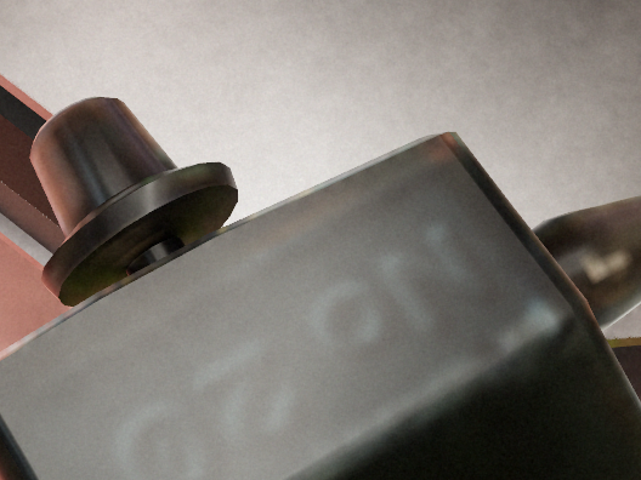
### For this image, determine the depth of the spot at pixel (460, 211). Round it. Tell me briefly.
Close to 24 cm.

### Depth check: which is nearer the camera, the spot at pixel (516, 78) or the spot at pixel (521, 333)? Tell me briefly.
The spot at pixel (521, 333) is closer.

### The spot at pixel (359, 267) or the spot at pixel (46, 212): which one is nearer the camera? Tell me briefly.
Pretty sure it's the spot at pixel (359, 267).

### Please tell me the depth of the spot at pixel (96, 267) as seen from the camera. Round it. Tell me briefly.
25 cm or so.

